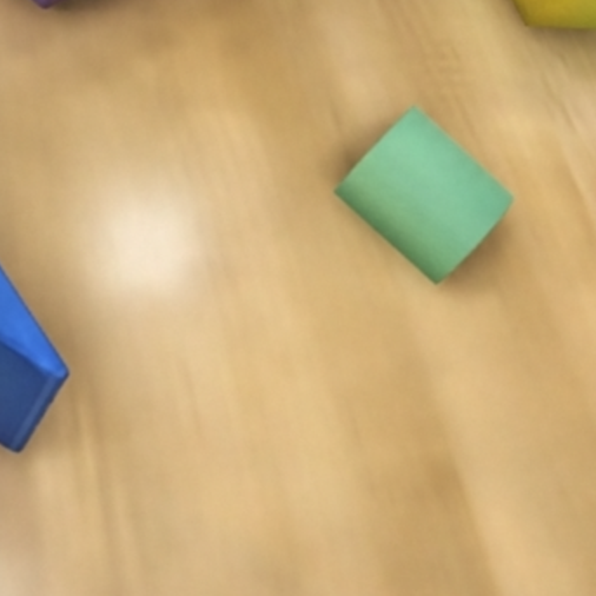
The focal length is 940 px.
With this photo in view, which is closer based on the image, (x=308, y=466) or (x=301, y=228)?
(x=308, y=466)

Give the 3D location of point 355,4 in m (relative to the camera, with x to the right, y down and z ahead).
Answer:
(0.017, -0.088, 0.277)

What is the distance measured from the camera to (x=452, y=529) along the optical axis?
209 mm

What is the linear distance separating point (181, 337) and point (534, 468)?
9.1 cm

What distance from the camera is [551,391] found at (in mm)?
240

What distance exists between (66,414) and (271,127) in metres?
0.094

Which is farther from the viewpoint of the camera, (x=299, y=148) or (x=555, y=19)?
(x=555, y=19)

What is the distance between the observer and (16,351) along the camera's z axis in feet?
0.483

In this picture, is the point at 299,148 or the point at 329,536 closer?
the point at 329,536

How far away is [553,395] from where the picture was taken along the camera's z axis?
240 millimetres

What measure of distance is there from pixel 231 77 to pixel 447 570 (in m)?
0.131

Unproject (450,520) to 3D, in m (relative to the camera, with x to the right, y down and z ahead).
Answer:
(0.034, 0.049, 0.210)

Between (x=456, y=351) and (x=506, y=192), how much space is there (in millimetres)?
45

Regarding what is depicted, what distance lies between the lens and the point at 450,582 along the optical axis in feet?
0.667

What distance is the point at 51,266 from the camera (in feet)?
0.648

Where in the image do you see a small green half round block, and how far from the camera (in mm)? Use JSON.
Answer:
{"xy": [452, 214], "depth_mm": 232}

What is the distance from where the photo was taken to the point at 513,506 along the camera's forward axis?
0.718 feet

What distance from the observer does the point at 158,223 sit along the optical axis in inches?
8.39
